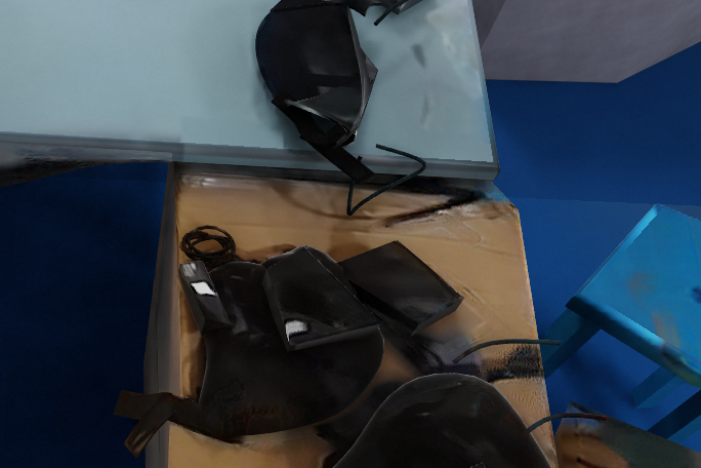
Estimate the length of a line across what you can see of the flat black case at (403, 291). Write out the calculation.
True size ≈ 11.0 cm
Opposite edges: (359, 254), (437, 321)
Apparent size = √((437 − 359)² + (321 − 254)²) = 103 px
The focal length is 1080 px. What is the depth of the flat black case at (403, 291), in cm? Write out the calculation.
Distance = focal length × true size ÷ apparent size = 1080 × 11.0 ÷ 103 = 115.3 cm
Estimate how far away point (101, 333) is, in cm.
180.6
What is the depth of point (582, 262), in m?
2.12
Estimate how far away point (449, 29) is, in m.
1.31
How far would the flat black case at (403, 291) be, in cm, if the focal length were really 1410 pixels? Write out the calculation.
Distance = focal length × true size ÷ apparent size = 1410 × 11.0 ÷ 103 = 150.6 cm
